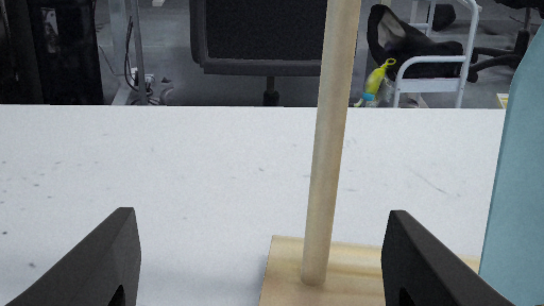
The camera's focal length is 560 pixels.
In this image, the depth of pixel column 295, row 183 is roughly 18.2 inches.
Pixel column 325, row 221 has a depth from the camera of 12.0 inches.
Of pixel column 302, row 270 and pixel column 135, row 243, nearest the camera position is pixel column 135, row 243.
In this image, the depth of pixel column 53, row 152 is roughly 19.7 inches.
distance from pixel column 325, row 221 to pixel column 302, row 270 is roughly 1.5 inches
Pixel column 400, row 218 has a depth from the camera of 4.1 inches.
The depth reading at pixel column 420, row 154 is 20.3 inches.
